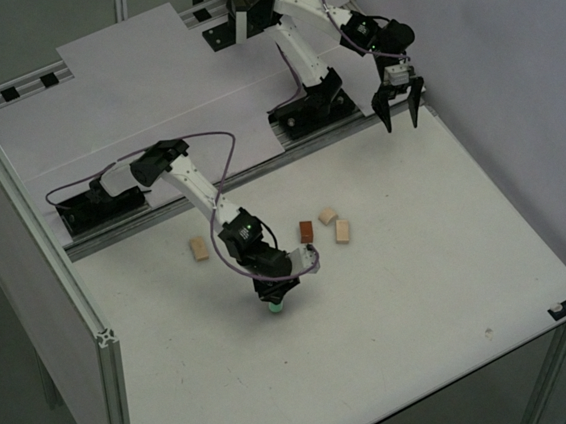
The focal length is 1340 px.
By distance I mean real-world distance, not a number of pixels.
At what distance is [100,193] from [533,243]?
1.054m

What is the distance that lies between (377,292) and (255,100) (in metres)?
0.660

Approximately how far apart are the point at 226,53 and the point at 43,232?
1.565m

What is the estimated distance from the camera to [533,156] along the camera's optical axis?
3230mm

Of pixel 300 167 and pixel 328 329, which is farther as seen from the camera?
pixel 300 167

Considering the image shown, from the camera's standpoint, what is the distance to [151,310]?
313.0 centimetres

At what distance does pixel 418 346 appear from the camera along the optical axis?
121.81 inches

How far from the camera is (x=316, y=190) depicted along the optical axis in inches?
131.84

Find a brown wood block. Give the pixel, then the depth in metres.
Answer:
(303, 232), 3.234 metres

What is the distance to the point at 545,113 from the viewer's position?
10.190 feet

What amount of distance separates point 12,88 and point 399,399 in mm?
1320

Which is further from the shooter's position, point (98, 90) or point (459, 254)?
point (98, 90)

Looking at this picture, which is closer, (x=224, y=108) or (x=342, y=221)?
(x=342, y=221)

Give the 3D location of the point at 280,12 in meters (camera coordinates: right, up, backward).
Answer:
(-0.006, 0.476, -3.202)

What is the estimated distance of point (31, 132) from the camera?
3.429 metres

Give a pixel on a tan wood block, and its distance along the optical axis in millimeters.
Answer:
[340,239], 3244 millimeters

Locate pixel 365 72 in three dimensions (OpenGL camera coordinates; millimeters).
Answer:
(221, 372, -3581)

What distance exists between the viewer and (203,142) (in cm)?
342.4

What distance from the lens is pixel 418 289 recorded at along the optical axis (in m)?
3.186
